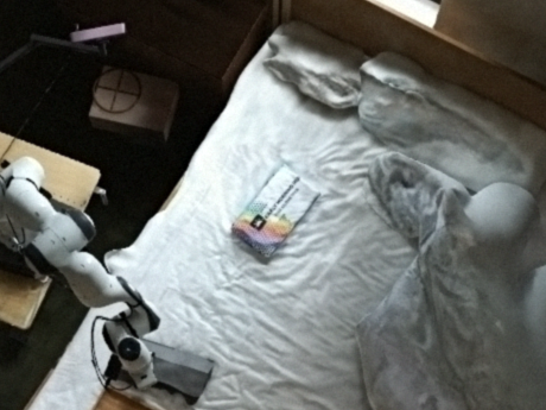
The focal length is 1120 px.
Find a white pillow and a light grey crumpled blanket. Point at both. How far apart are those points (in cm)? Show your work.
White pillow: pixel (454, 126), depth ≈ 373.9 cm
Light grey crumpled blanket: pixel (459, 382), depth ≈ 345.3 cm
Offset across the image ≈ 83.0 cm
Depth offset = 373.9 - 345.3 = 28.6 cm
Total distance = √(offset across the image² + depth offset²) = √(83.0² + 28.6²) = 87.8 cm
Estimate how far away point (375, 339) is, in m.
3.584
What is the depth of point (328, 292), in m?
3.746
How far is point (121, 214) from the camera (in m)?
4.577
